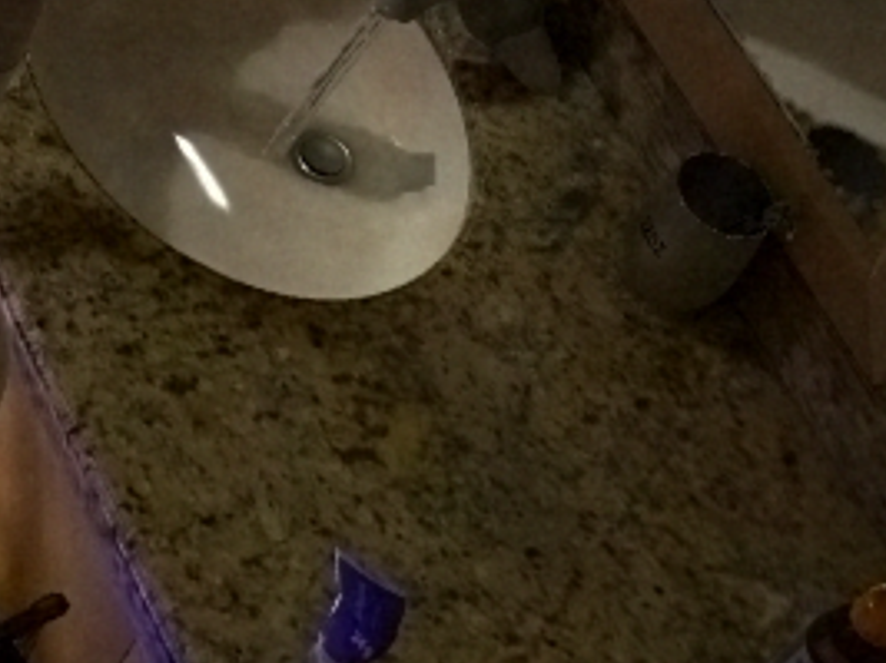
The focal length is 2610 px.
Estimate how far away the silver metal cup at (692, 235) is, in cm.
193.0
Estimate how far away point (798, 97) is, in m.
1.897
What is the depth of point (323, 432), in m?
1.804
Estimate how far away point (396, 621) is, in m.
1.625
